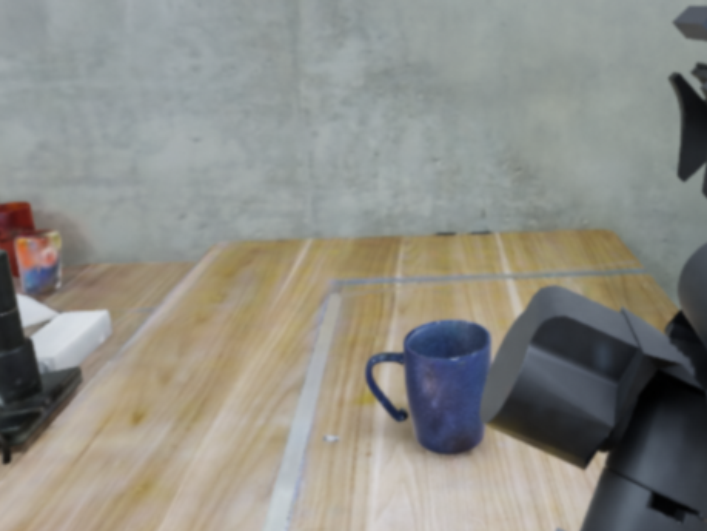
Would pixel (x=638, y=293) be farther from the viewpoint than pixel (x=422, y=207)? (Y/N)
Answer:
N
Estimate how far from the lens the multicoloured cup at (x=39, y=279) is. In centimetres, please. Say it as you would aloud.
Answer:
one hundred twenty-seven centimetres
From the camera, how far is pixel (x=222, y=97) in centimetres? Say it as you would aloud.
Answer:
one hundred twenty-eight centimetres
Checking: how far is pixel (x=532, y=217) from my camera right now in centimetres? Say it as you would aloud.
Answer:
one hundred twenty-nine centimetres
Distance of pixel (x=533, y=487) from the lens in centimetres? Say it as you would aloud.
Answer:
sixty-three centimetres
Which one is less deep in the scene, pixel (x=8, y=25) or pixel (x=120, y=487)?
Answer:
pixel (x=120, y=487)
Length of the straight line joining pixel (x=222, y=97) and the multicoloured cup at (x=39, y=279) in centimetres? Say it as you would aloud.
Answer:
forty-three centimetres
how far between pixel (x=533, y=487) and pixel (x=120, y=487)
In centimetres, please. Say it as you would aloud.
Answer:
thirty-seven centimetres
